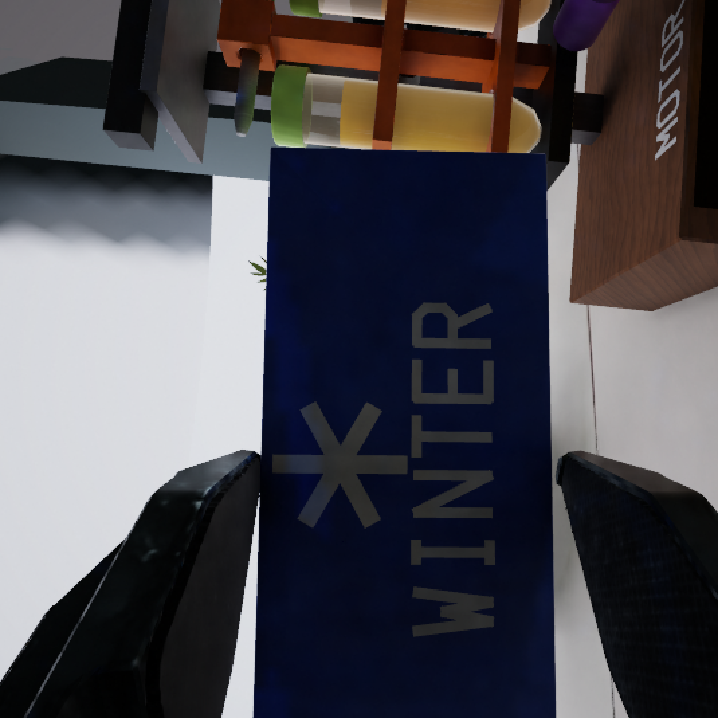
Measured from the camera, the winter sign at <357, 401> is 10.0 centimetres away.
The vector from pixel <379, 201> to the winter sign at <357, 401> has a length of 3.4 centimetres.
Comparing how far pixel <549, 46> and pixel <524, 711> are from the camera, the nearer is pixel <524, 711>.
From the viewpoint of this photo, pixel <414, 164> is 10.5 centimetres away.
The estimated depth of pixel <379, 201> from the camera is 10.4 centimetres.
